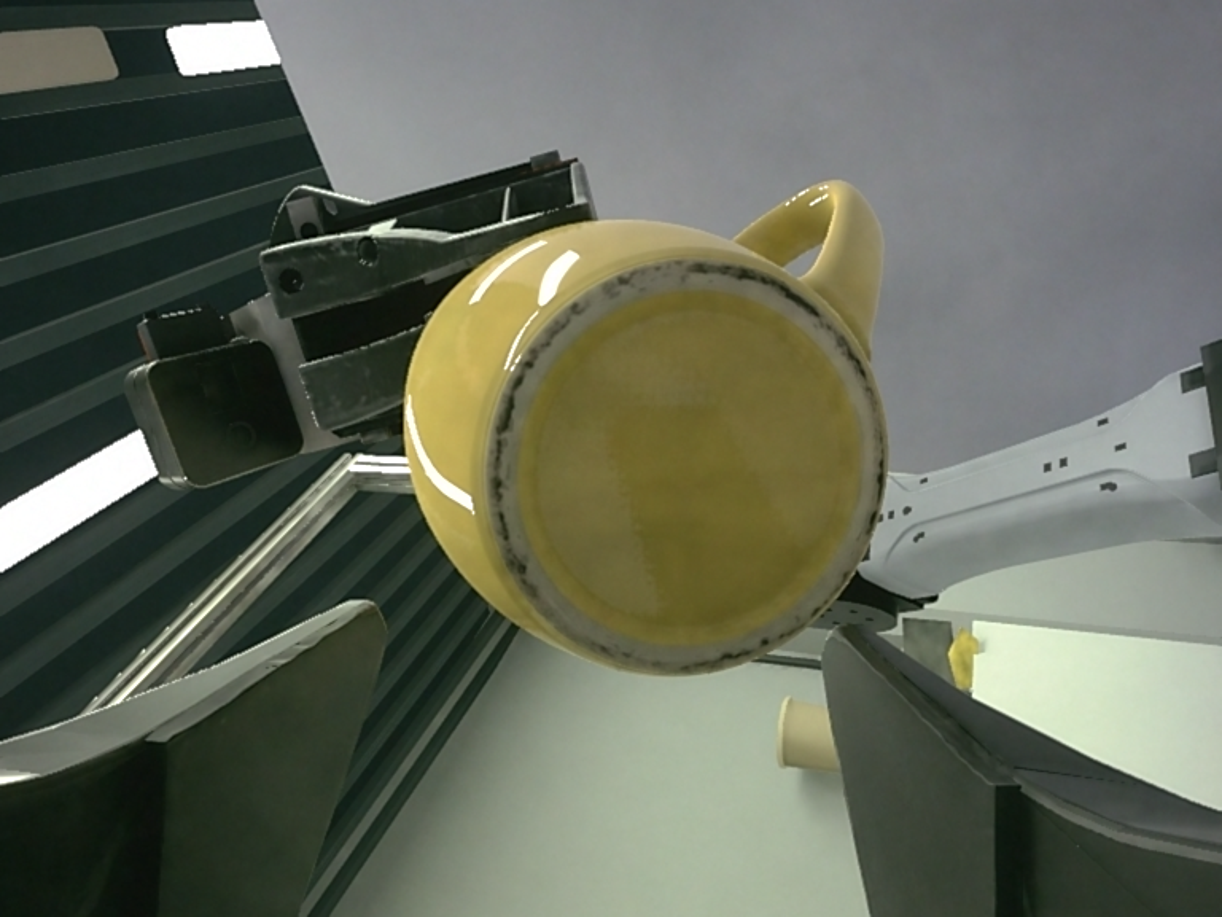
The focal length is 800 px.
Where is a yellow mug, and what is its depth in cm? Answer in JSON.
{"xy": [576, 395], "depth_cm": 10.2}
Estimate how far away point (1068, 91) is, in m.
0.548
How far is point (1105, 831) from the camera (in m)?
0.067
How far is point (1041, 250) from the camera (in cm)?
61.1
